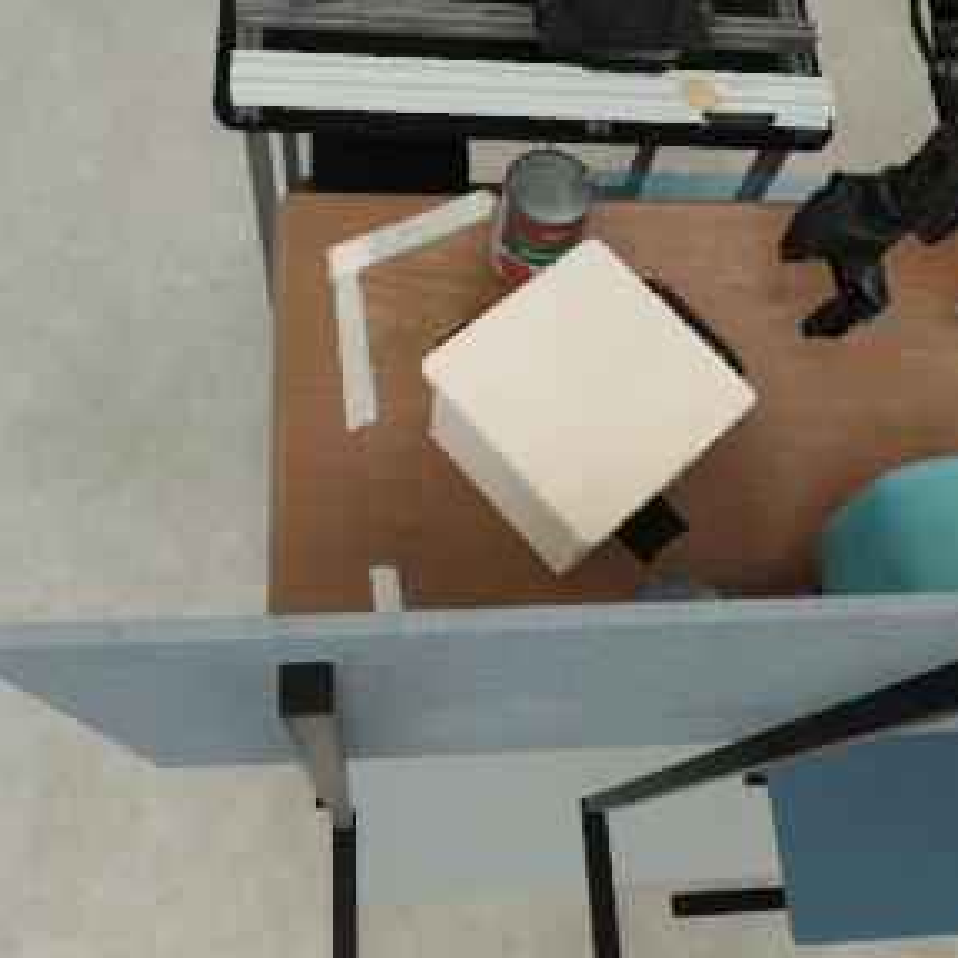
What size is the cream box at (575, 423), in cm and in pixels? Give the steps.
Physical size ~ 16.7 cm
Edges: (490, 501), (684, 325)
Size in pixels = sqrt((684 - 490)**2 + (501 - 325)**2) = 262 px
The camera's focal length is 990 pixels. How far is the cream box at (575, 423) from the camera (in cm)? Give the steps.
Depth = focal length * physical size / size in pixels = 990 * 16.7 / 262 = 63.1 cm
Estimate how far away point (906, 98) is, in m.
1.746
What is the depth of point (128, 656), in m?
0.357
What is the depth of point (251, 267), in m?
1.477
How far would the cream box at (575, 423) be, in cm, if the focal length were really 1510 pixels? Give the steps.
Depth = focal length * physical size / size in pixels = 1510 * 16.7 / 262 = 96.2 cm
